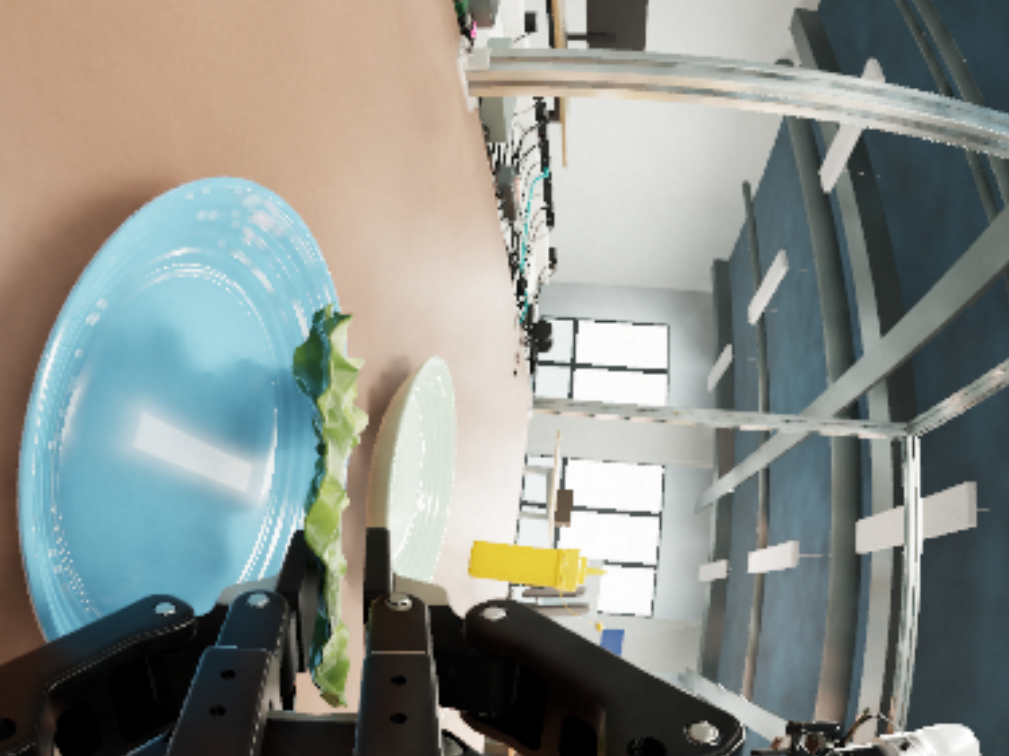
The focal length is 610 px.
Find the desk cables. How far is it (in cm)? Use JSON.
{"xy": [542, 133], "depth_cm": 118.5}
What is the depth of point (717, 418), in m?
1.580
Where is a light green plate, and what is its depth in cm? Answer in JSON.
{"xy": [402, 482], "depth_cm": 48.8}
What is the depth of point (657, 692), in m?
0.085
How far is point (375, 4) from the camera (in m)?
0.351
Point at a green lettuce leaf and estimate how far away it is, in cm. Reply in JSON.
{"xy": [318, 356], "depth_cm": 20.4}
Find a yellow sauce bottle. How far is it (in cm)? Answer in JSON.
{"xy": [520, 560], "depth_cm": 86.2}
